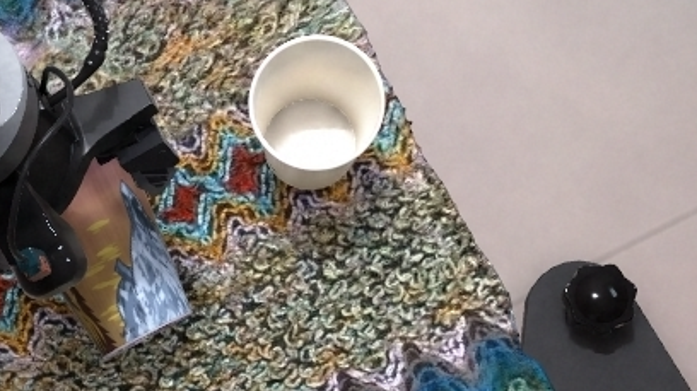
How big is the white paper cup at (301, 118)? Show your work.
Real span ≈ 8.1 cm
Edge pixels: (266, 159), (361, 51)
Apparent span = √((361 − 266)² + (159 − 51)²) = 144 px
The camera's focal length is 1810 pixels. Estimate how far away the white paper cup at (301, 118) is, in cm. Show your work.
Depth = focal length × real span / apparent span = 1810 × 8.1 / 144 = 101.8 cm
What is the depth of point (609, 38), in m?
1.764
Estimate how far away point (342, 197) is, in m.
1.045
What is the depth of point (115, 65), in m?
1.069
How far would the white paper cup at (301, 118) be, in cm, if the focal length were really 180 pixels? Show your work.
Depth = focal length × real span / apparent span = 180 × 8.1 / 144 = 10.1 cm
